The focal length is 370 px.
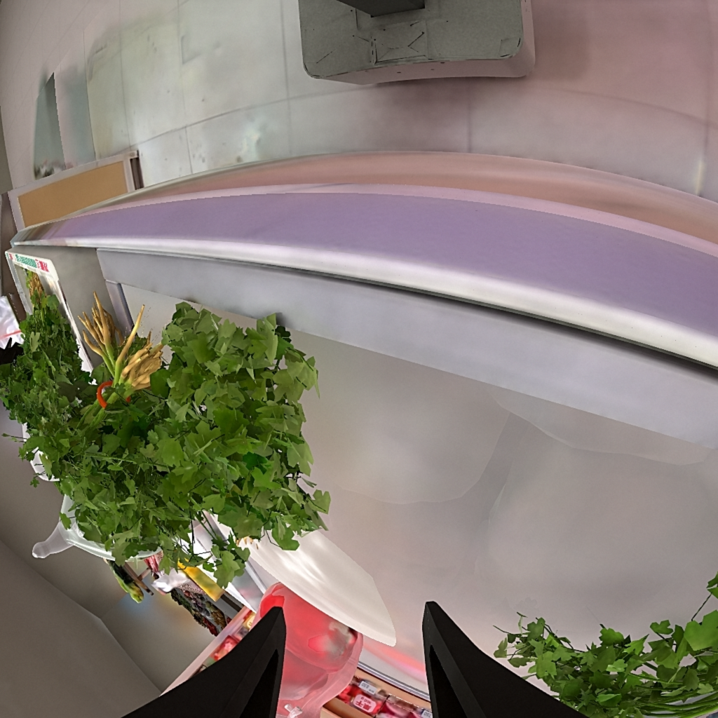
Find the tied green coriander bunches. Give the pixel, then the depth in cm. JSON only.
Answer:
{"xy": [119, 518], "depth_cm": 24.9}

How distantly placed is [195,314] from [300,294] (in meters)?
0.09

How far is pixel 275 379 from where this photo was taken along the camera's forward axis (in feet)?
0.62

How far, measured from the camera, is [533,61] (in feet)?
1.83

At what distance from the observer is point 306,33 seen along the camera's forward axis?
0.62m

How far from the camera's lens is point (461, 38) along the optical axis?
19.38 inches

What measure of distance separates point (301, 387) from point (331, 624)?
38.0 cm

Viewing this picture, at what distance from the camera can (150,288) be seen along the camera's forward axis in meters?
0.23

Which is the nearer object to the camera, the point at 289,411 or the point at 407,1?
the point at 289,411

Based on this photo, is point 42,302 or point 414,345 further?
point 42,302

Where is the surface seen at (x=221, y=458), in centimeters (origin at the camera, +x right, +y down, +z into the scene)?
(-8.4, 6.1, 20.9)

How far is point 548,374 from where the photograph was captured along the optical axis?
11.3 centimetres

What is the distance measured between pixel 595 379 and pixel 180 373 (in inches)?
8.28

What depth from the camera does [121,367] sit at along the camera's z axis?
242 mm

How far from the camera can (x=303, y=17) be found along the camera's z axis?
59.6 cm

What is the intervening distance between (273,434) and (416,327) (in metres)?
0.11

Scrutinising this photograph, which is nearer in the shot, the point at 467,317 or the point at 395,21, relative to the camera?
the point at 467,317

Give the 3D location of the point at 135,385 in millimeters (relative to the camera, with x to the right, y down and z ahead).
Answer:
(-165, 20, 240)
